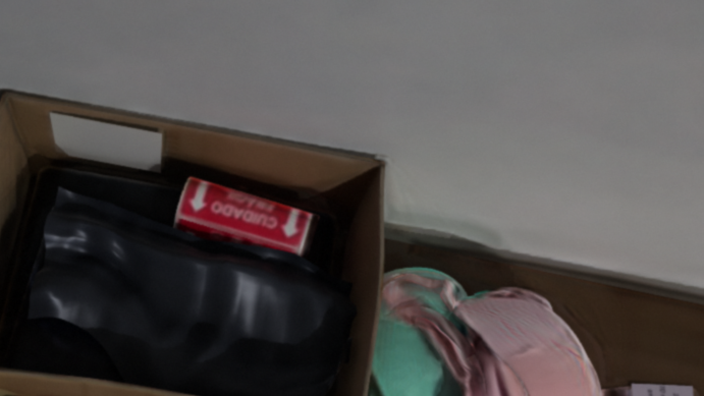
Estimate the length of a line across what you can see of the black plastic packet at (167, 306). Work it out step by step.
Physical size: about 24.6 cm
Opposite edges: (40, 270), (349, 358)
Size in the image = sqrt((349 - 40)^2 + (358 - 270)^2) = 321 px
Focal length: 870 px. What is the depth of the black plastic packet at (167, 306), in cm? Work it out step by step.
Distance from the camera = focal length * physical size / size in the image = 870 * 24.6 / 321 = 66.7 cm
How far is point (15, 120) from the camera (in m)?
0.701
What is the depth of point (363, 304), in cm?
68.3
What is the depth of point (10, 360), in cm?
65.3
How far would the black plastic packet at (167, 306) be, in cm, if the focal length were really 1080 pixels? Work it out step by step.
Distance from the camera = focal length * physical size / size in the image = 1080 * 24.6 / 321 = 82.8 cm
